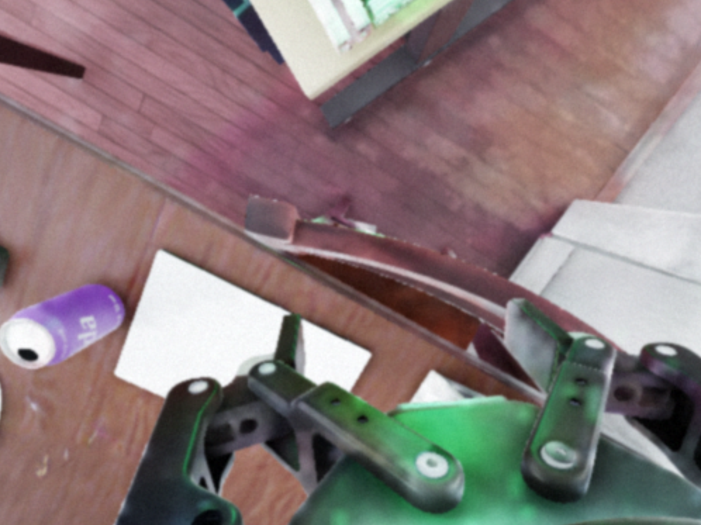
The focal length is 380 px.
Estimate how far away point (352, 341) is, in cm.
51.2
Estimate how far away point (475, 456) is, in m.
0.082
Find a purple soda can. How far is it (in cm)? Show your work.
Position in the image: (42, 339)
Edges: (50, 298), (73, 354)
Size in the image = √((73 − 50)² + (354 − 298)²) = 61 px
True size ≈ 6.7 cm
Depth = focal length × true size / size in the image = 380 × 6.7 / 61 = 41.7 cm
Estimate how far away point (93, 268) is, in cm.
49.3
